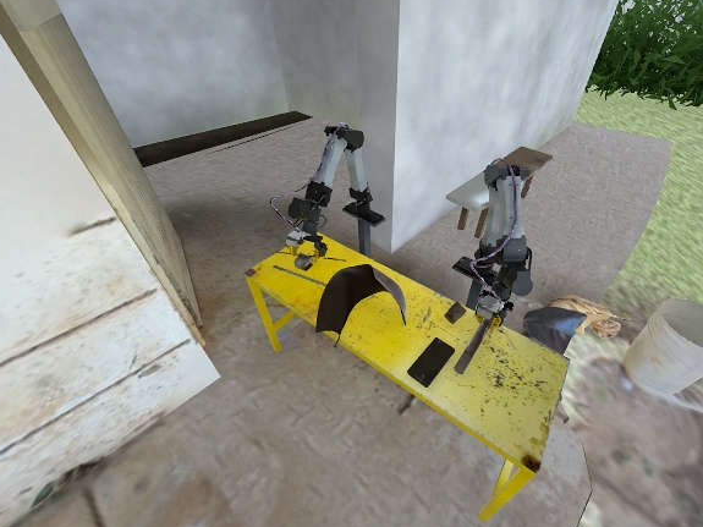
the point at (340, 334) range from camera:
0.95 m
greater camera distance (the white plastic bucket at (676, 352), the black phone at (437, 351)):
the white plastic bucket
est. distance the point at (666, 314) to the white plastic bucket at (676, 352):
0.29 m
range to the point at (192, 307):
1.55 m
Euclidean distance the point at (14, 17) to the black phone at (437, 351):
1.34 m
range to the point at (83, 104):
1.11 m
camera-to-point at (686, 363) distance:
1.25 m
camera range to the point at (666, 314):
1.44 m
